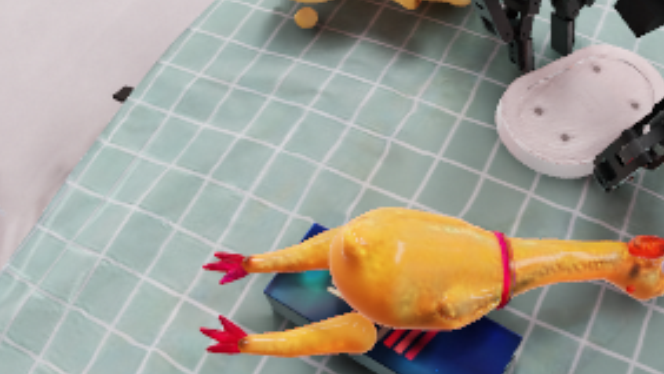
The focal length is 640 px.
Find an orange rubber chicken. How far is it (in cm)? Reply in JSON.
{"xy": [377, 259], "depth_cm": 35.6}
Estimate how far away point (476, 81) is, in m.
0.531
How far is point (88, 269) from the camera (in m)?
0.467
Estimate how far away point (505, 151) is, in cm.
50.0
